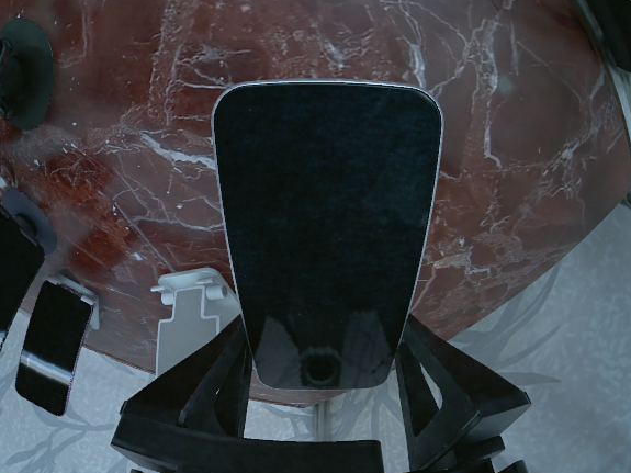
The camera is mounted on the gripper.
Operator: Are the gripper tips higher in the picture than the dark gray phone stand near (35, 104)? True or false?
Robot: False.
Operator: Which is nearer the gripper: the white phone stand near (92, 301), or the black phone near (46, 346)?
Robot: closer: the white phone stand
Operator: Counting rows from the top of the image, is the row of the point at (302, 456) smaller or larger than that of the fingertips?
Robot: The row number is larger for the point at (302, 456).
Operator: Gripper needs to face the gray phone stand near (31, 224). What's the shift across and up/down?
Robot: 27.5 cm to the left and 3.1 cm up should do it.
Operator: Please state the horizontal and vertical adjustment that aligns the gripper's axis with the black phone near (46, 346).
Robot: The in-plane displacement from the gripper axis to the black phone near (46, 346) amounts to 29.4 cm to the left and 9.0 cm down.
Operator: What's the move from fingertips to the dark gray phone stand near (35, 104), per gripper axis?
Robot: 19.4 cm to the left, 12.9 cm up and 4.2 cm forward in the hand's frame.
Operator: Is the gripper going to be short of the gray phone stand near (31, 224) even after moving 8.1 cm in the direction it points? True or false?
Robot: False.
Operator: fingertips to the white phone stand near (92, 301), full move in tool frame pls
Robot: In the end effector's frame, the offset from the fingertips to the white phone stand near (92, 301) is 24.3 cm to the left, 6.9 cm down and 7.2 cm forward.
